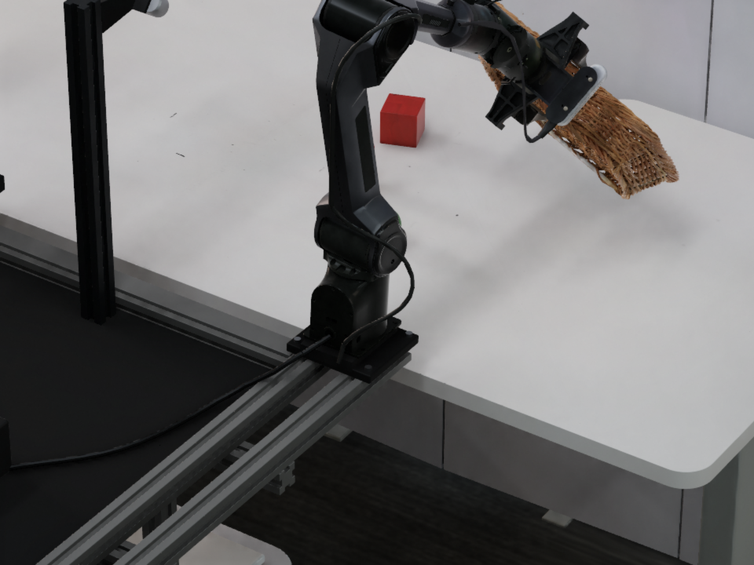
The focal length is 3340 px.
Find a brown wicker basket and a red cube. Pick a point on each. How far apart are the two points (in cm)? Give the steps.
Brown wicker basket: at (594, 122), depth ≈ 405.6 cm
Red cube: at (409, 113), depth ≈ 436.8 cm
Offset in the image plane ≈ 23.5 cm
Depth offset = 436.8 − 405.6 = 31.2 cm
Distance = √(offset in the image plane² + depth offset²) = √(23.5² + 31.2²) = 39.1 cm
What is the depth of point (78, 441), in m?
3.781
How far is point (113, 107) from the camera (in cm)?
446.0
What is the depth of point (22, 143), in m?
4.377
